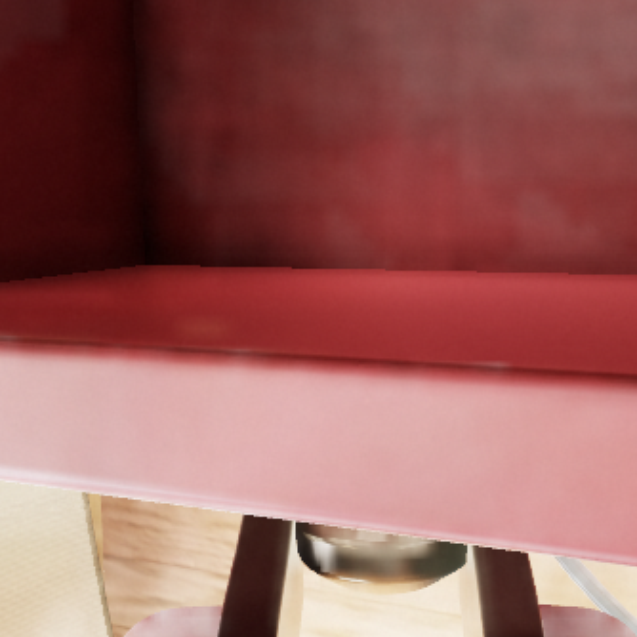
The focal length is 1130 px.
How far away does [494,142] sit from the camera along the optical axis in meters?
0.188

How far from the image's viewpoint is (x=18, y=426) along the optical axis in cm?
12.3

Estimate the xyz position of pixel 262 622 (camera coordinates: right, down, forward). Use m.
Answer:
(-0.006, 0.035, 0.133)

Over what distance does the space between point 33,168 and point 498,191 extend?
0.081m

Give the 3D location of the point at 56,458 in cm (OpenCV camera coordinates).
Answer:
(-2.7, 1.5, 12.0)

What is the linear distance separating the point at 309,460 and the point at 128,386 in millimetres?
21

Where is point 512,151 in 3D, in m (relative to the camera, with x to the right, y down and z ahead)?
(0.032, -0.028, 0.187)

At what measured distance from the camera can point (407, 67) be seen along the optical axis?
0.638ft

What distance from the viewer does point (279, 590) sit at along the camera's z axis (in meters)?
0.138

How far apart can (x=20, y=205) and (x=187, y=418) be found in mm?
99

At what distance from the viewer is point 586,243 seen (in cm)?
18.2

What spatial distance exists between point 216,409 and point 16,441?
26 millimetres

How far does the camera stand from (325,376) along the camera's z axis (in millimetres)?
103

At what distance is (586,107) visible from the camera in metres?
0.180

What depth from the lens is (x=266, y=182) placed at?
0.211 meters

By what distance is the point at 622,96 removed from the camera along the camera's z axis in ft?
0.579
